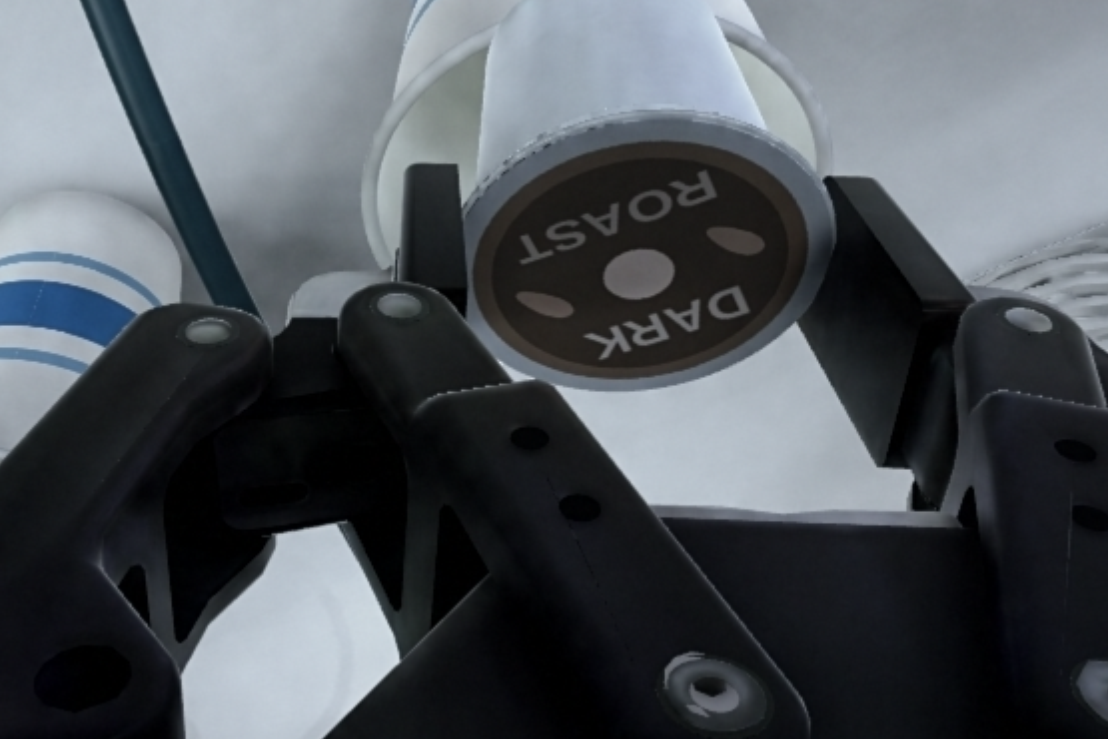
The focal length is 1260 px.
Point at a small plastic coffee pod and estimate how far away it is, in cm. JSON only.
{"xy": [661, 244], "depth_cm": 15.8}
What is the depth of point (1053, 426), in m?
0.10
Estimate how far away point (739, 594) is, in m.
0.09
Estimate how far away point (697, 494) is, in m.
0.50
